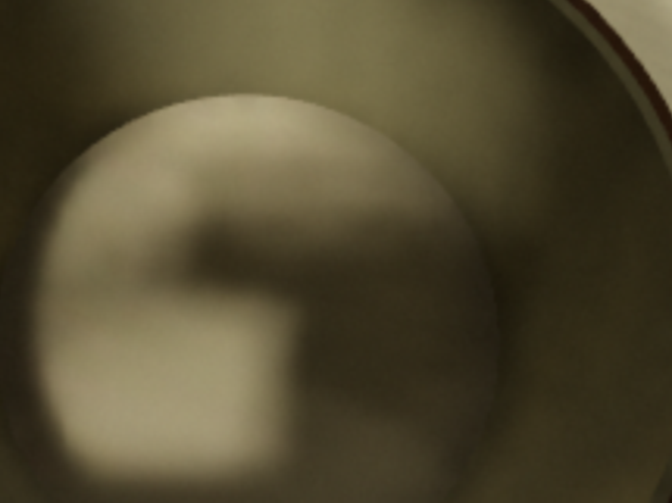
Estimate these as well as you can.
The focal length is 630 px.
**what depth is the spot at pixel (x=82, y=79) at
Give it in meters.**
0.074 m.

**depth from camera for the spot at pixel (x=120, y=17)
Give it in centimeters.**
6.8 cm.

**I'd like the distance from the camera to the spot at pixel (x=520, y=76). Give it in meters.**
0.074 m.

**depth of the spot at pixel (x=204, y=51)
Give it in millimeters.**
85 mm.

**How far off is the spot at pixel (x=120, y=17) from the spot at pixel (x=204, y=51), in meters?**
0.018 m.

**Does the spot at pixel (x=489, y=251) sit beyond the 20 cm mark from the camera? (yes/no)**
No.

